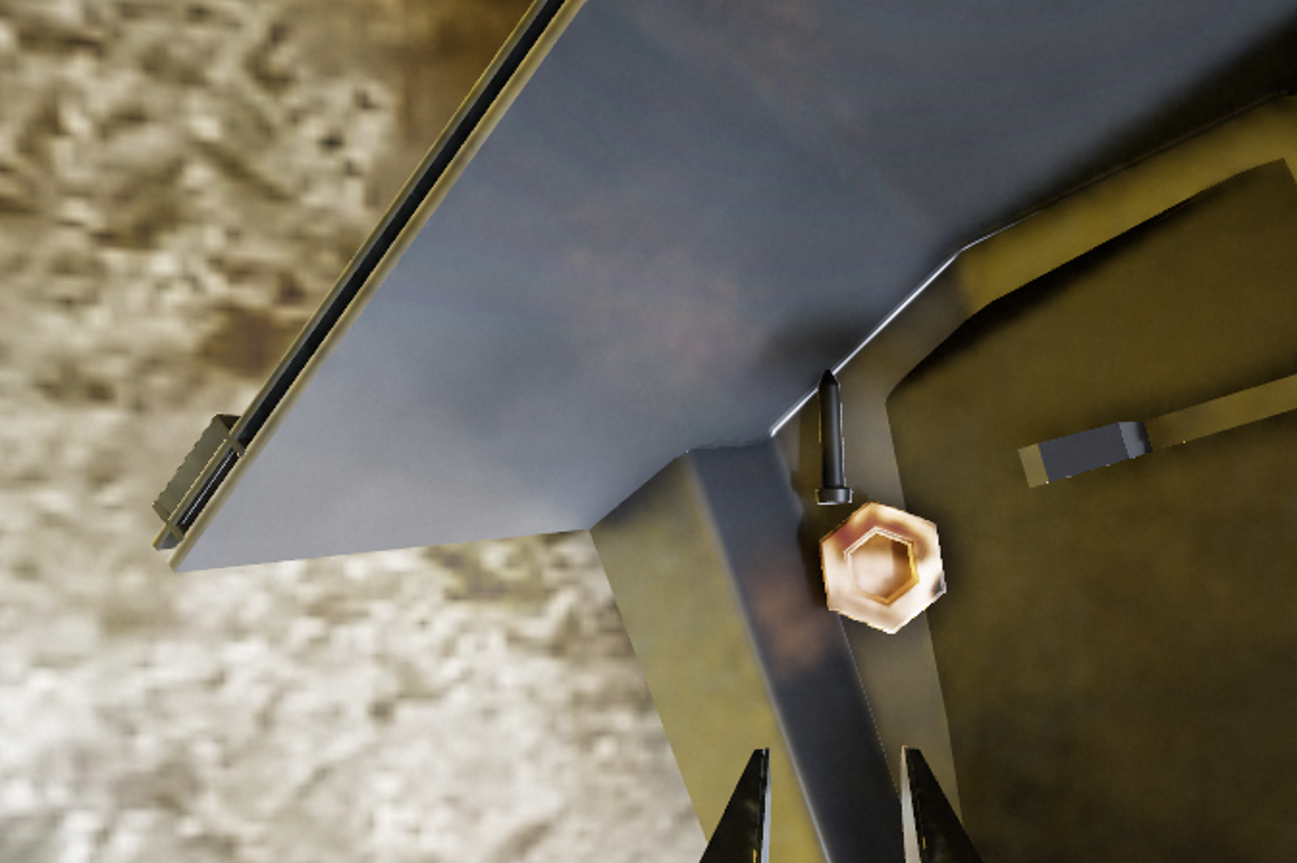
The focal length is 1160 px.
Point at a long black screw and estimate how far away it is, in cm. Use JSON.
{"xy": [829, 490], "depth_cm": 23.0}
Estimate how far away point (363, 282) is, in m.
0.13
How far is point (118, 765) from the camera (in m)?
0.23
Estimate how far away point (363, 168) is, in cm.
21.9
